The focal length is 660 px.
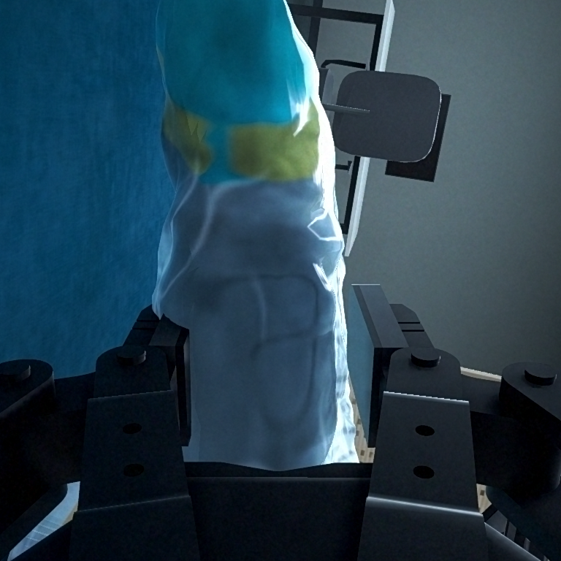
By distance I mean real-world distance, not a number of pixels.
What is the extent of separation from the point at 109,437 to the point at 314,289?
54 mm

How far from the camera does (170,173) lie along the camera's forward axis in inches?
5.60

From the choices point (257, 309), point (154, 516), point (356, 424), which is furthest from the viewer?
point (356, 424)

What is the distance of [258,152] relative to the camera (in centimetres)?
11.7

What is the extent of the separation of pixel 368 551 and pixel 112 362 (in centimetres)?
6.5

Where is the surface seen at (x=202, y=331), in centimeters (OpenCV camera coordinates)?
(-1.5, 1.0, 12.8)

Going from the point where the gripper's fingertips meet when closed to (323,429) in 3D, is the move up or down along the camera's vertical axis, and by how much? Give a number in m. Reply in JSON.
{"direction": "down", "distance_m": 0.018}

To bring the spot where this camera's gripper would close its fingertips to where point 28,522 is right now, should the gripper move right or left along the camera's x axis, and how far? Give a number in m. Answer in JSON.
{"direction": "left", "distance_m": 0.041}

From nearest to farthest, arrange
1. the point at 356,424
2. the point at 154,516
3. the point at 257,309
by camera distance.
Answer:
the point at 154,516 < the point at 257,309 < the point at 356,424

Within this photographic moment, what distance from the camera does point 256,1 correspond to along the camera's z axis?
0.110m

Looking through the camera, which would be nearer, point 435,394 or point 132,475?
point 132,475

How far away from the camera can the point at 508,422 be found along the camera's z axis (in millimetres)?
108

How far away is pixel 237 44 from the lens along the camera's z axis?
11.2 centimetres

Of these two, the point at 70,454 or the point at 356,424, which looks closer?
the point at 70,454

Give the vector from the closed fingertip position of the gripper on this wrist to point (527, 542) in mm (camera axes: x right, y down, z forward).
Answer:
(176, 174, 311)

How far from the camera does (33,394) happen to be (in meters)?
0.105

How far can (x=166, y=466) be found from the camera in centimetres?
7.9

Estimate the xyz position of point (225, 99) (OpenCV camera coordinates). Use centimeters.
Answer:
(-1.0, -3.2, 11.5)

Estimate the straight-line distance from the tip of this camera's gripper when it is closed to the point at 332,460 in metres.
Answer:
0.036

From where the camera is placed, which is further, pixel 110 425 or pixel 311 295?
pixel 311 295

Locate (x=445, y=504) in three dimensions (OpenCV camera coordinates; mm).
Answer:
(18, 25, 72)

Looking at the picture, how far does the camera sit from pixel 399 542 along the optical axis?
0.064 metres

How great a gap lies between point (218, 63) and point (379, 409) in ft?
0.229

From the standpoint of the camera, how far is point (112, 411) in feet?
0.295

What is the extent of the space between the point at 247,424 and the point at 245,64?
68 mm

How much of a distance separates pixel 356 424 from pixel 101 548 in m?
1.182
